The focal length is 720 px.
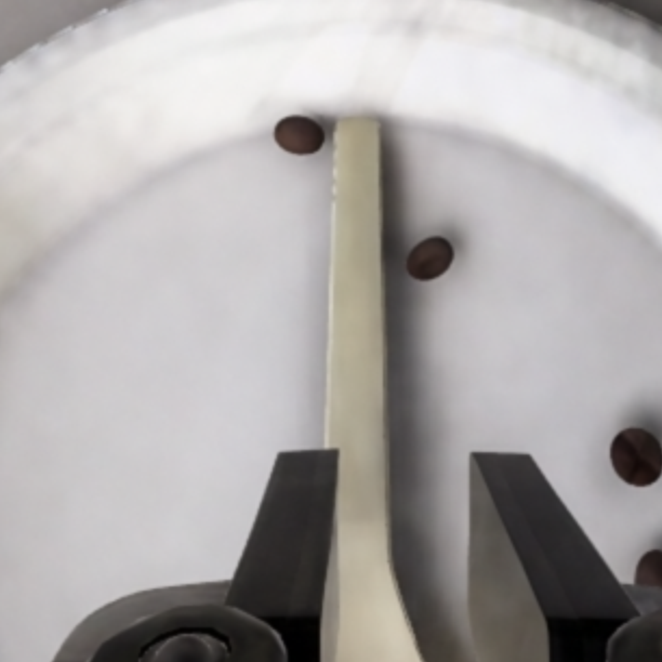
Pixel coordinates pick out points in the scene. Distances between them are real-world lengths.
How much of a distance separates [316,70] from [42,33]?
2.72 inches

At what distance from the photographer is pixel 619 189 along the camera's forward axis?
14.8 cm

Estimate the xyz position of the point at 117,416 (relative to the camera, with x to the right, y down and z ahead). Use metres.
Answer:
(-0.041, 0.015, 0.144)

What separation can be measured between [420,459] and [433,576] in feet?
0.07

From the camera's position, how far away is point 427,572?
5.34 inches

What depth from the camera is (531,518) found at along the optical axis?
0.07m

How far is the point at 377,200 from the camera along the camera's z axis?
0.14 meters

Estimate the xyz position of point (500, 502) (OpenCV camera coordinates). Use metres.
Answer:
(0.017, 0.016, 0.071)

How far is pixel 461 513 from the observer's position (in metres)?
0.14

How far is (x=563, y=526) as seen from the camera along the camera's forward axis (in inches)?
2.64

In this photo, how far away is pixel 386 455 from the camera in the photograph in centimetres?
13.1

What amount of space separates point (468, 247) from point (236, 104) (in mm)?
59

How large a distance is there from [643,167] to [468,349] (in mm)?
53

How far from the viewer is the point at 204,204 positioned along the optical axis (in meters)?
0.15

